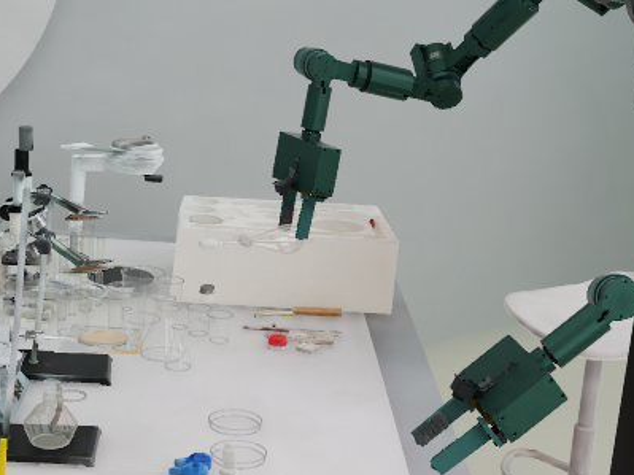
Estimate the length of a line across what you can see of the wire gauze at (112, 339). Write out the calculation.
True span ≈ 11.5 cm
Opposite edges: (63, 338), (142, 341)
Span in pixels = √((142 - 63)² + (341 - 338)²) = 79 px
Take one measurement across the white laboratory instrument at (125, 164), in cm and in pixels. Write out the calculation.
True span ≈ 18.9 cm
Opposite edges: (71, 174), (163, 158)
Span in pixels = √((163 - 71)² + (174 - 158)²) = 93 px
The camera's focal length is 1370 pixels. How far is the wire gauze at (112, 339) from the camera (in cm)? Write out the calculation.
Depth = focal length · true span / span in pixels = 1370 · 11.5 / 79 = 199.4 cm
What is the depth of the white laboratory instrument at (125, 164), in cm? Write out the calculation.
Depth = focal length · true span / span in pixels = 1370 · 18.9 / 93 = 278.4 cm
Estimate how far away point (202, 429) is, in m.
2.164
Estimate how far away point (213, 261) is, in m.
2.765
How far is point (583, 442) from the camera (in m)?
3.090
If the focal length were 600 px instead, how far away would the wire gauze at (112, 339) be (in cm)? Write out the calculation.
Depth = focal length · true span / span in pixels = 600 · 11.5 / 79 = 87.3 cm
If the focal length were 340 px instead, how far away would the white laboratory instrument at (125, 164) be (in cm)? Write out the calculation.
Depth = focal length · true span / span in pixels = 340 · 18.9 / 93 = 69.1 cm
